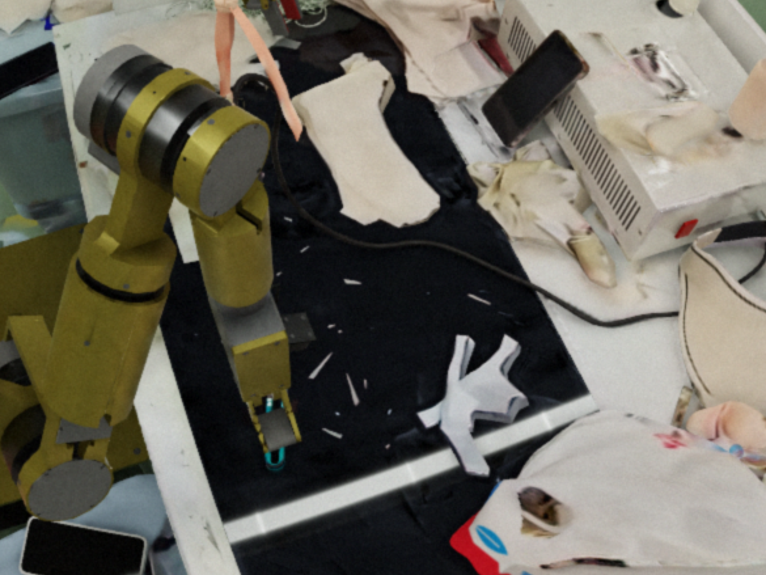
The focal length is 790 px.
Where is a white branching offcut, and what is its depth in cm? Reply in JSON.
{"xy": [494, 398], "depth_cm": 80.1}
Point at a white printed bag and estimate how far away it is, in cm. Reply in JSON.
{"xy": [692, 545], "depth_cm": 68.0}
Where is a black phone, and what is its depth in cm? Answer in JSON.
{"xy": [533, 98], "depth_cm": 97.7}
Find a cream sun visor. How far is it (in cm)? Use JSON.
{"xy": [745, 346], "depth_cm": 83.3}
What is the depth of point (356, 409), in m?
0.795
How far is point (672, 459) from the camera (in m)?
0.751
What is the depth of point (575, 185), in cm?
95.6
